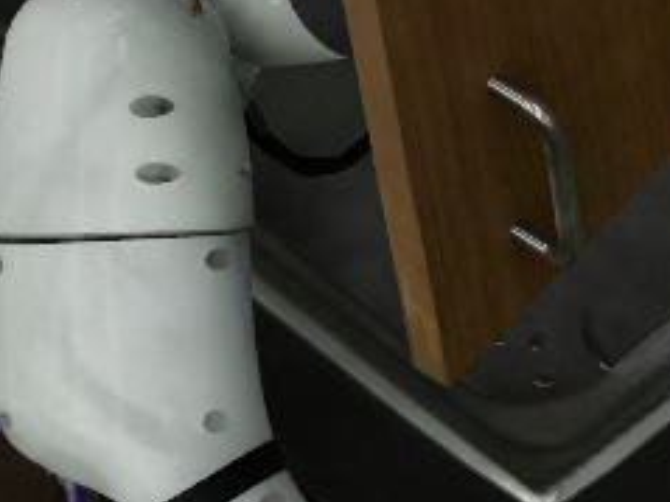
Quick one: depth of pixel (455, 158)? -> about 3.17 m
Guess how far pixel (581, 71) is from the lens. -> about 3.22 m
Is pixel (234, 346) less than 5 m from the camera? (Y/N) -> Y
